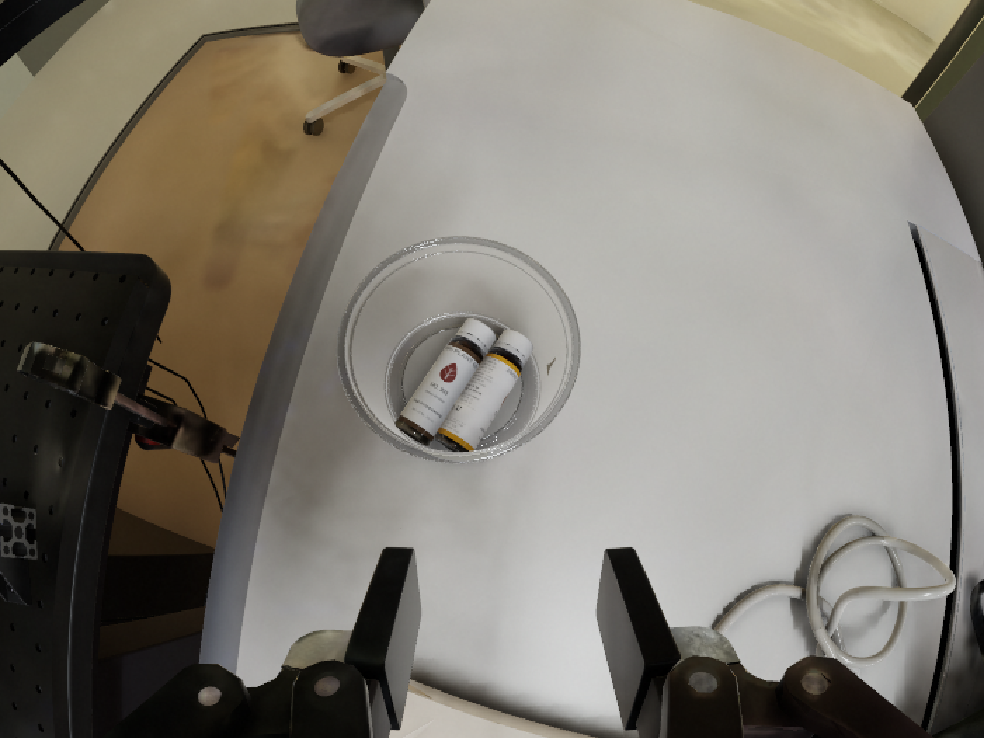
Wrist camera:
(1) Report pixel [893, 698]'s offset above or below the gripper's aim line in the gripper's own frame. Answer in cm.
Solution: down 24.1
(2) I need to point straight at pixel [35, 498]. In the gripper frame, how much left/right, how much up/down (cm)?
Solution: left 28.1 and down 4.4
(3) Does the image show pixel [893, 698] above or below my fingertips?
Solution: Below.
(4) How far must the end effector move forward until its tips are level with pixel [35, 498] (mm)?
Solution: 67
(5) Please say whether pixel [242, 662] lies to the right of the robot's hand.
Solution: No.
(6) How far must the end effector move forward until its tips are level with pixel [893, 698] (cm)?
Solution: 6.0
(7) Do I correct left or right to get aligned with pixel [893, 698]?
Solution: right
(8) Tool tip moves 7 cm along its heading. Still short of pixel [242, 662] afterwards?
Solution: Yes.
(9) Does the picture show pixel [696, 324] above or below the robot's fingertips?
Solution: Above.
